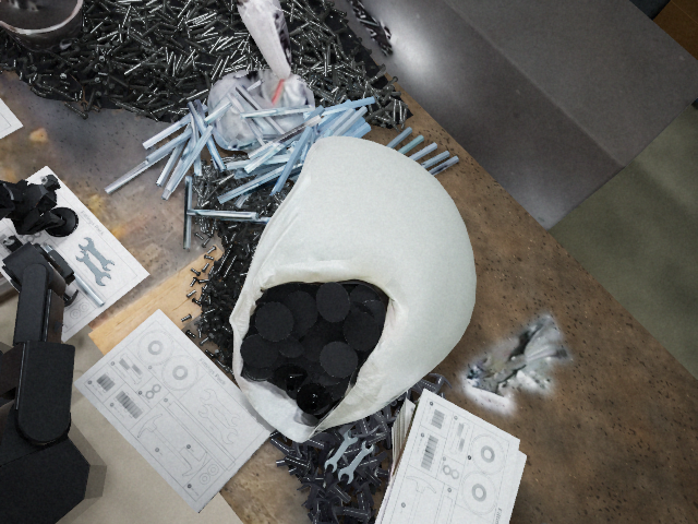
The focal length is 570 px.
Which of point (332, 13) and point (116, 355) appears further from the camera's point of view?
point (332, 13)

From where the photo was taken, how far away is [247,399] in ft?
4.082

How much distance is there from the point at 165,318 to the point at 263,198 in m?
0.352

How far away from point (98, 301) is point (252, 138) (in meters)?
0.524

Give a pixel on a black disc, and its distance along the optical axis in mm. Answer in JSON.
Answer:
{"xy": [290, 383], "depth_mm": 1169}

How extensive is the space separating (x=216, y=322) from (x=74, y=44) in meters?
0.792

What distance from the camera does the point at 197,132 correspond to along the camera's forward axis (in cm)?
141.7

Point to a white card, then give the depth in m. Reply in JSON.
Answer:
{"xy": [219, 426], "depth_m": 1.216}

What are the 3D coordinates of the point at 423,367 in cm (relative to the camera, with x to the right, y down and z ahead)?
(14.5, 20.4, 111.2)

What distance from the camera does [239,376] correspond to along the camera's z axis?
1162 mm

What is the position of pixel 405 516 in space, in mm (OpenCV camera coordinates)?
(99, 449, 1011)

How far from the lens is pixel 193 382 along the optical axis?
1.238 meters

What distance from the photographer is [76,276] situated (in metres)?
1.271

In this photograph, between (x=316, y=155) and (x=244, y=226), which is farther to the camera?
(x=244, y=226)

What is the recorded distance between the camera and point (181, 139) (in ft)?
4.629

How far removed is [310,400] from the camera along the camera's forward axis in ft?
3.860

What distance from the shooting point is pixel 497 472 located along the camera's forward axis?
1.117 m

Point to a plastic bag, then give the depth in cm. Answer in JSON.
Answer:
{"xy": [269, 42], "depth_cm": 139.7}

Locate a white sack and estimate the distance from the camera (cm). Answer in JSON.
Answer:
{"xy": [358, 236], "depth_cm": 106.8}

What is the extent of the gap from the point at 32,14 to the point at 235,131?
21.41 inches

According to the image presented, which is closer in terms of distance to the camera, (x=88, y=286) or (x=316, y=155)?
(x=316, y=155)
